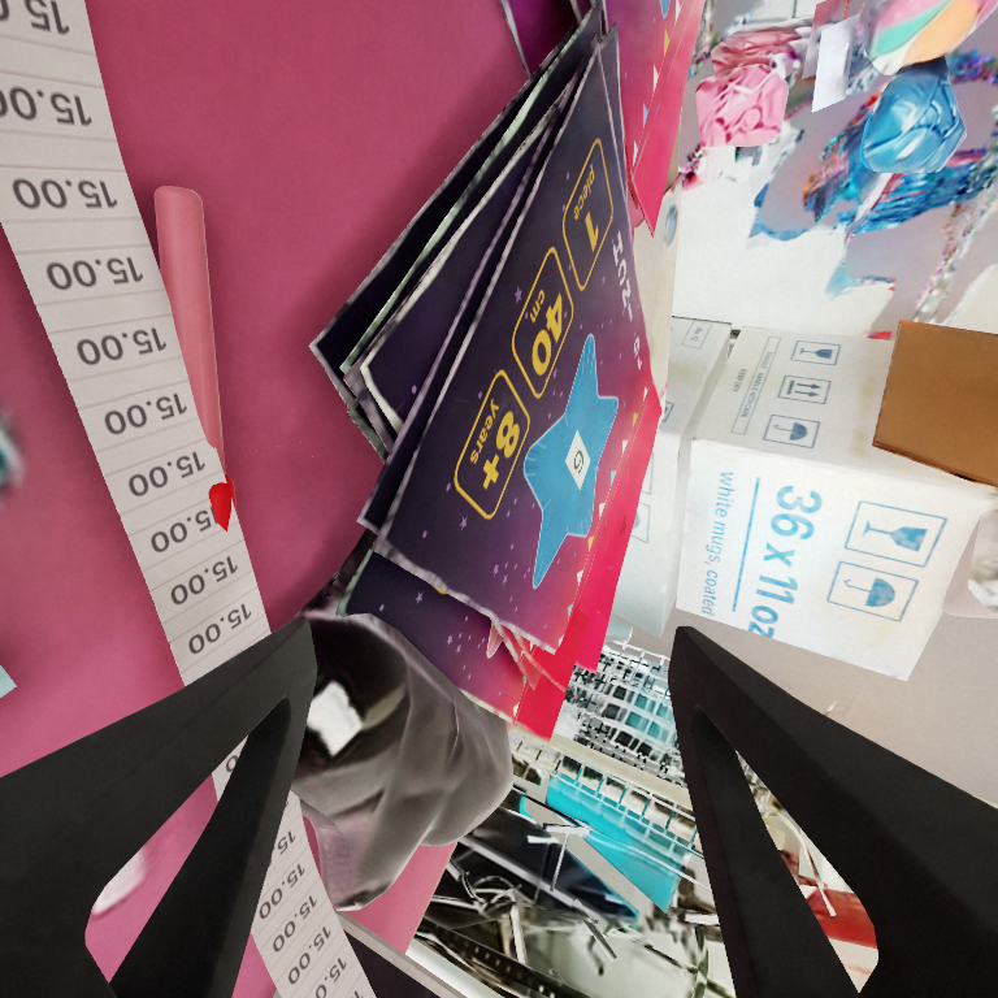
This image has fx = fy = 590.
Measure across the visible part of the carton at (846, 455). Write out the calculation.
True size ≈ 43.1 cm
Edges: (817, 653), (864, 338)
Apparent size = √((864 - 817)² + (653 - 338)²) = 318 px
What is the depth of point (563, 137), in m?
0.177
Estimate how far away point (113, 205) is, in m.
0.101
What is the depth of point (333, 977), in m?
0.172
